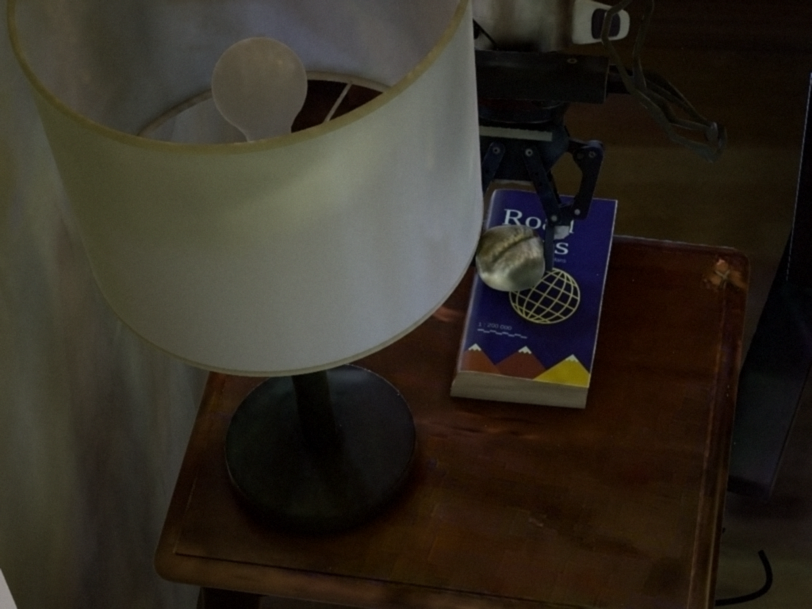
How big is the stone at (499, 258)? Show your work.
Physical span: about 5.3 cm
Opposite edges: (475, 258), (543, 258)
Apparent span = 543 - 475 = 68 px
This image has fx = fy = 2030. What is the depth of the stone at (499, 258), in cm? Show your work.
Distance from the camera = focal length * physical span / apparent span = 2030 * 5.3 / 68 = 158.2 cm
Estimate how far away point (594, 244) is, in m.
1.650
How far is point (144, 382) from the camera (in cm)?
181.3
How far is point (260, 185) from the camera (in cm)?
113.7
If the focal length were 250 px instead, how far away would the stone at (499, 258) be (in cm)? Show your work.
Distance from the camera = focal length * physical span / apparent span = 250 * 5.3 / 68 = 19.5 cm
